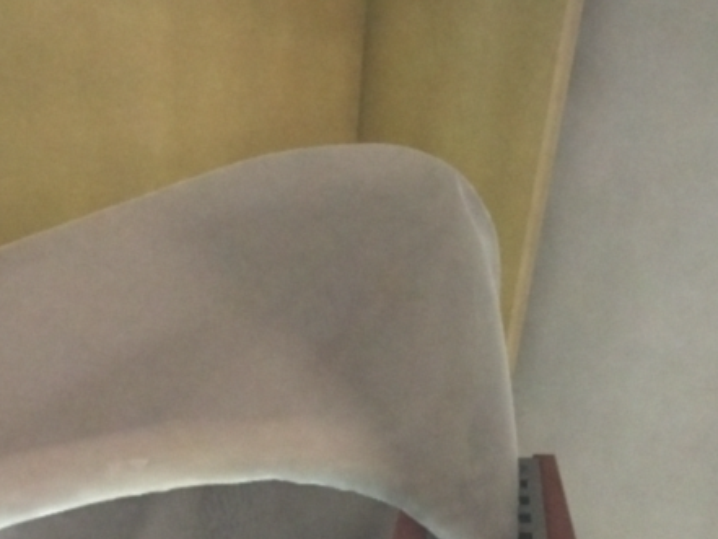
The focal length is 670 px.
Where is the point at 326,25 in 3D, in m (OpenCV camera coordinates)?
(-0.008, -0.083, 0.267)

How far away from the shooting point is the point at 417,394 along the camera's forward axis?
84mm

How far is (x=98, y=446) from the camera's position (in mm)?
70

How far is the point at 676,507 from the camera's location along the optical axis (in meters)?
0.276

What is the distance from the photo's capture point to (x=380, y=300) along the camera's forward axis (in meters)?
0.097

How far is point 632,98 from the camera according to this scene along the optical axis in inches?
10.66

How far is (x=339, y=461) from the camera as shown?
0.073m

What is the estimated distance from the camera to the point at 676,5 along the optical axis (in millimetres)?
257

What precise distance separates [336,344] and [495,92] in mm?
189

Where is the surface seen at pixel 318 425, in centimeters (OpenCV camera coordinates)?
(-0.4, 1.8, 7.4)

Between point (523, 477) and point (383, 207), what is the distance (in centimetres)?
5.4

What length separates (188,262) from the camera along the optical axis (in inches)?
4.00

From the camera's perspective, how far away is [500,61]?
0.250 meters

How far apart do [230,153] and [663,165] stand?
16.4 centimetres

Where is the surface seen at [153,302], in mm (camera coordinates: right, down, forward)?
(-25, 5, 93)
